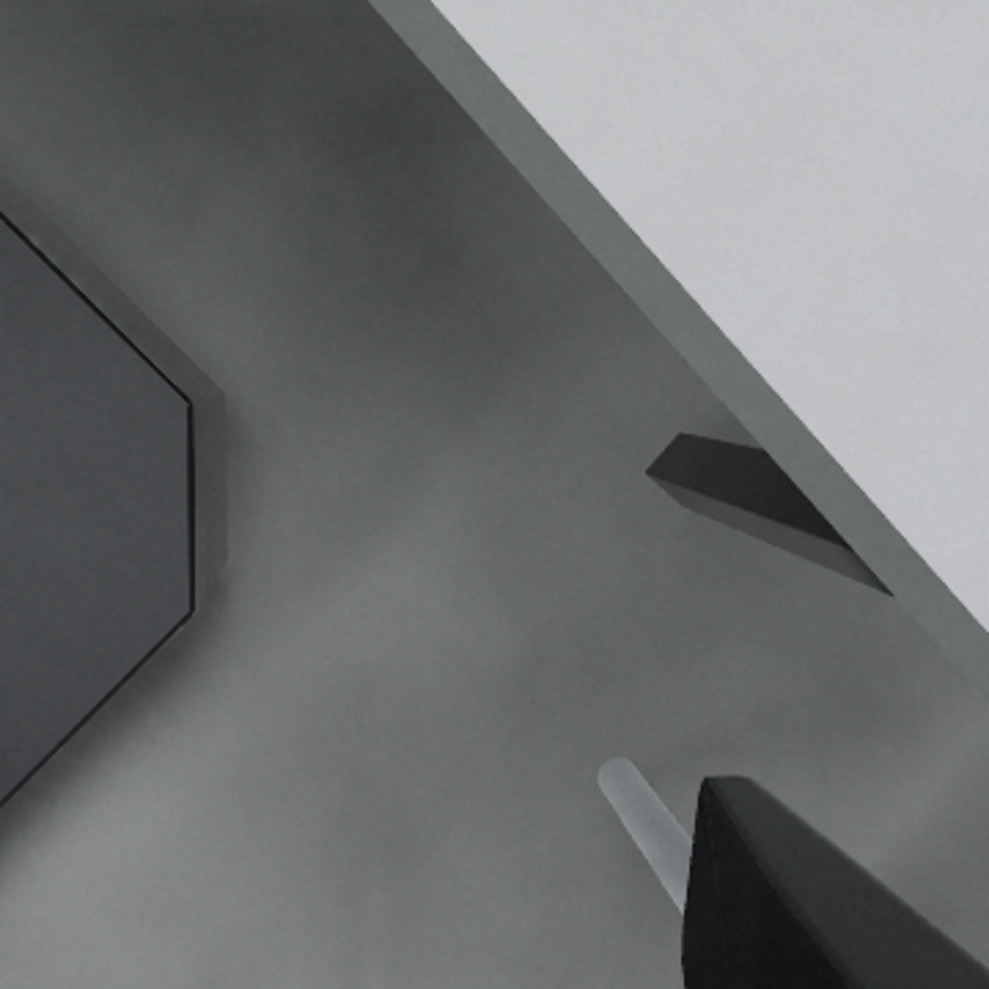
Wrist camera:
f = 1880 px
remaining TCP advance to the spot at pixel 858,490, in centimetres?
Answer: 15.4 cm
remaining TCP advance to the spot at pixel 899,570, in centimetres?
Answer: 16.8 cm
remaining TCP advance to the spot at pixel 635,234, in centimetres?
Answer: 16.9 cm
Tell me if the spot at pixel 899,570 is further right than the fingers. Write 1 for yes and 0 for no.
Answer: 1
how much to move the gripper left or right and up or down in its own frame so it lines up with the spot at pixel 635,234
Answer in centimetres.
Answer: right: 4.3 cm, down: 3.0 cm
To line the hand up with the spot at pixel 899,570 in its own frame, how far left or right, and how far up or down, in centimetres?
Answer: right: 9.0 cm, down: 8.6 cm
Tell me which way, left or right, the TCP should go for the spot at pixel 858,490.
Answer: right
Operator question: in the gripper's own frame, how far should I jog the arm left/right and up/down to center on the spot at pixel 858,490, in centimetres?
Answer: right: 7.7 cm, down: 6.4 cm
